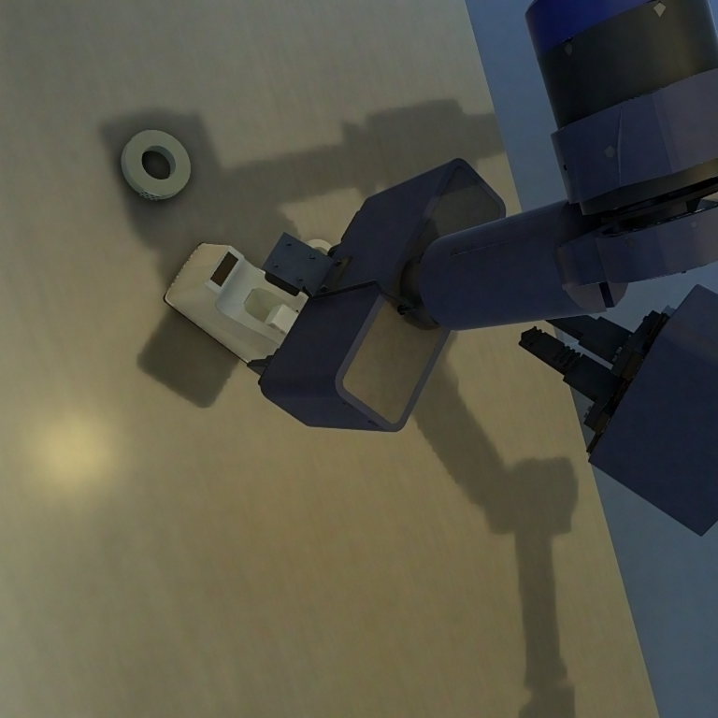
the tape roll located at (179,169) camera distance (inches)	19
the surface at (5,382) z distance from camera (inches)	17
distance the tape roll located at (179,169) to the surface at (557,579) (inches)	21
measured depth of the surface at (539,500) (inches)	27
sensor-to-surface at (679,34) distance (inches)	8
